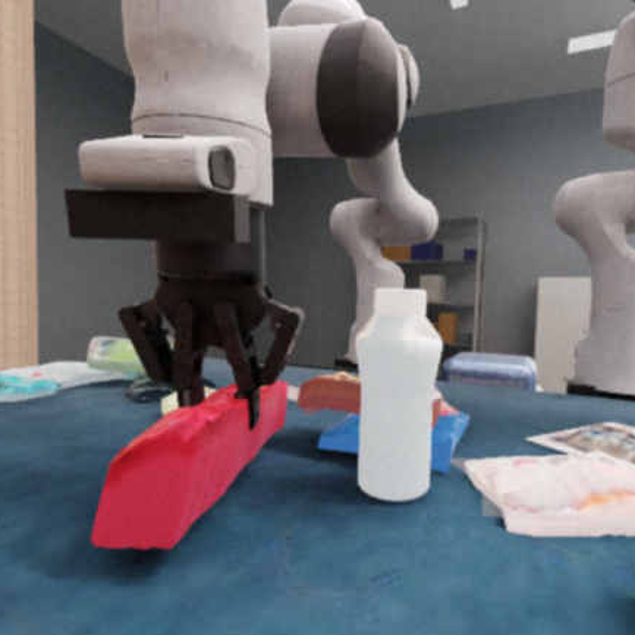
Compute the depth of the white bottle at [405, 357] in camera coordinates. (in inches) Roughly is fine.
12 inches
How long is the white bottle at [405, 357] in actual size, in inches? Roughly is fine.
5 inches
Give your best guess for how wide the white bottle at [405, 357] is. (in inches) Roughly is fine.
2 inches
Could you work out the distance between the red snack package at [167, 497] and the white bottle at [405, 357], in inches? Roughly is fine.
7 inches
